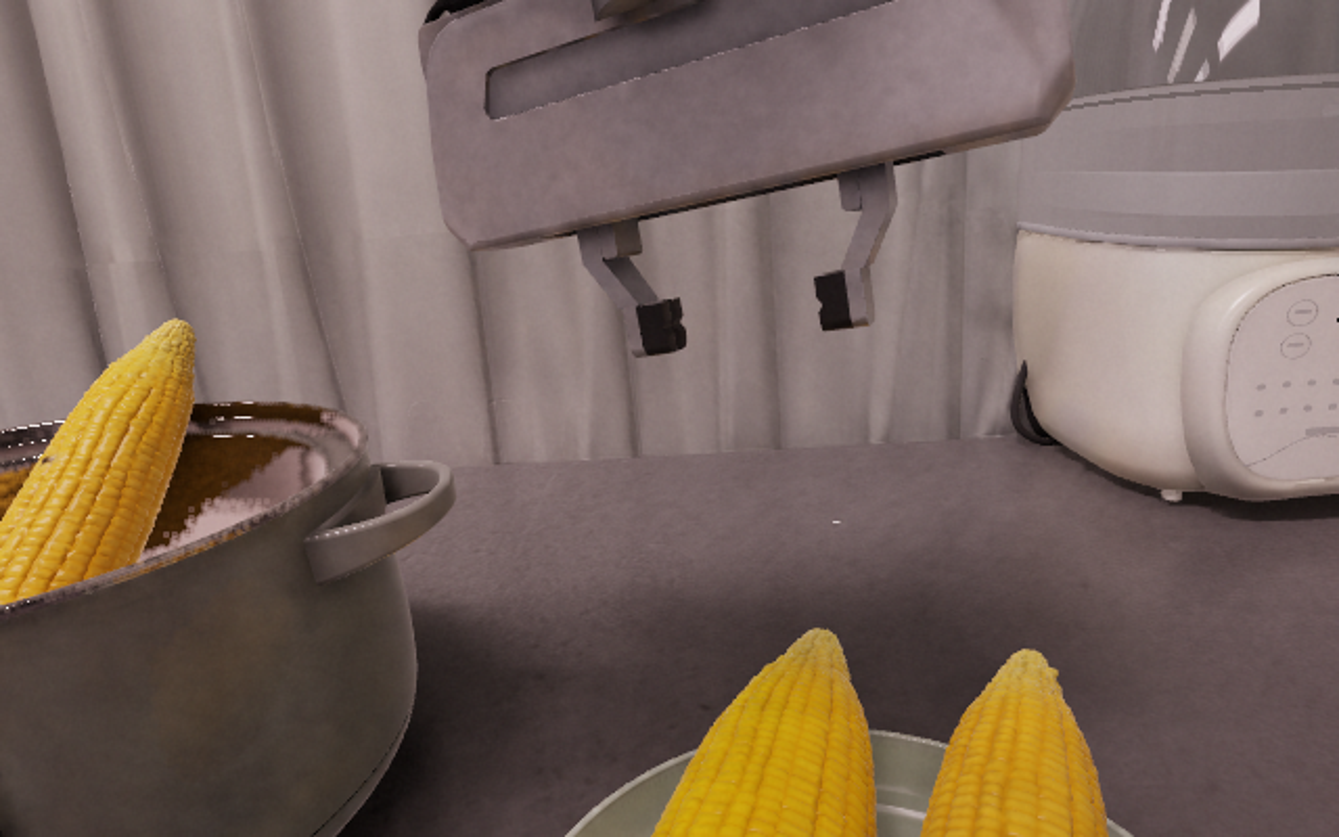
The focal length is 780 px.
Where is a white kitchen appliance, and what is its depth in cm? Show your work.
Pixel: (1206, 348)
Edges: (1173, 499), (1177, 238)
Apparent size = √((1177 - 1173)² + (499 - 238)²) = 261 px
Physical size ≈ 17.4 cm
Distance = focal length × physical size / apparent size = 780 × 17.4 / 261 = 52.0 cm
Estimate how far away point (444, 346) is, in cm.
68.2
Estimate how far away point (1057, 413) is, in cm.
61.0
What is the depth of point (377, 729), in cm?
28.5
